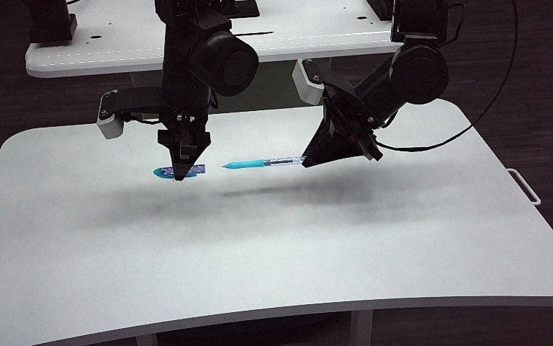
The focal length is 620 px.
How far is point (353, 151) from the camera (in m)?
0.79
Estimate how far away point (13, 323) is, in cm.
64.7
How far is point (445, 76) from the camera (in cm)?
67.6
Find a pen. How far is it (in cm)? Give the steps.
Location: (255, 164)
Endpoints: (221, 166), (304, 159)
Size in the image = √((304 - 221)² + (166 - 159)²) = 83 px
Real size ≈ 10.8 cm
Distance = focal length · real size / size in the image = 620 · 10.8 / 83 = 80.7 cm
